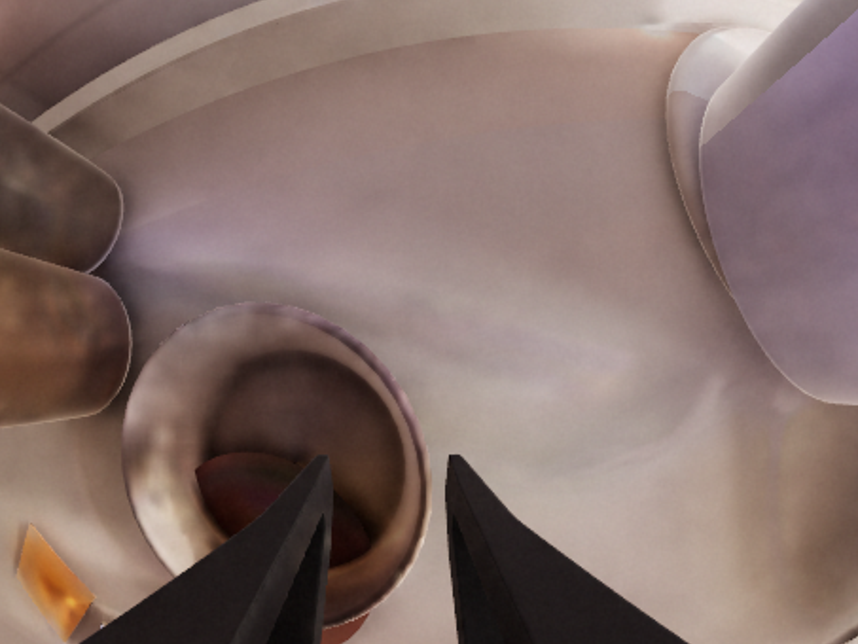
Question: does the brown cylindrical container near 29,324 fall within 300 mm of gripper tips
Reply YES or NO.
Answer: YES

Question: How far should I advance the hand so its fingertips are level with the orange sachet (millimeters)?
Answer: 19 mm

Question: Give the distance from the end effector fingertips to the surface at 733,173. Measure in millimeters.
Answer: 147 mm

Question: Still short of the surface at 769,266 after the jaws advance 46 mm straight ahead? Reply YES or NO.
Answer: NO

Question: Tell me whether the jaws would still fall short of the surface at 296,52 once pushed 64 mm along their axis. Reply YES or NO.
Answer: YES

